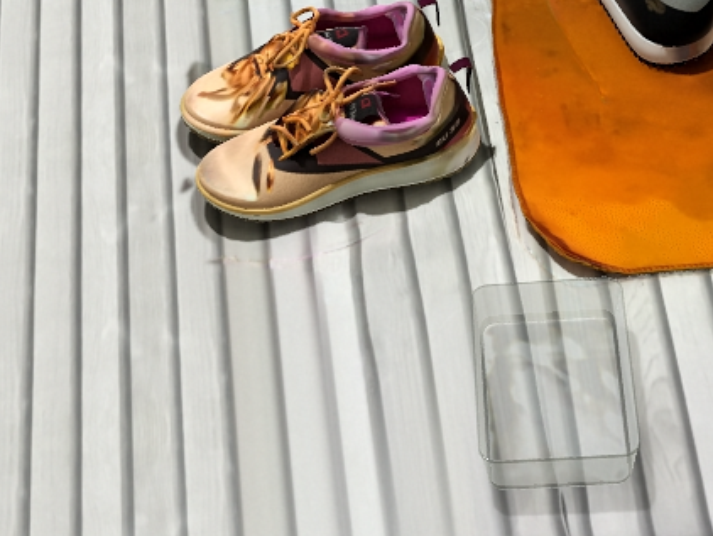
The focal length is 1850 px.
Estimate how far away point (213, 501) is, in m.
1.449
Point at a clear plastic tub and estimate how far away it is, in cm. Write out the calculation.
Pixel: (541, 335)
Endpoints: (474, 387), (633, 379)
Size in pixels = √((633 - 474)² + (387 - 379)²) = 159 px
True size ≈ 12.2 cm
Distance from the camera = focal length · true size / size in pixels = 1850 · 12.2 / 159 = 141.9 cm
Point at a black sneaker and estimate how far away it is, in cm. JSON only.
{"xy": [678, 4], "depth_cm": 163.3}
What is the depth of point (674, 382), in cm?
146.0
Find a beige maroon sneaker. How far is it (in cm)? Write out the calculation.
Pixel: (267, 164)
Endpoints: (196, 174), (467, 101)
Size in pixels = √((467 - 196)² + (174 - 101)²) = 281 px
True size ≈ 24.4 cm
Distance from the camera = focal length · true size / size in pixels = 1850 · 24.4 / 281 = 160.6 cm
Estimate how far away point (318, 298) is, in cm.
156.7
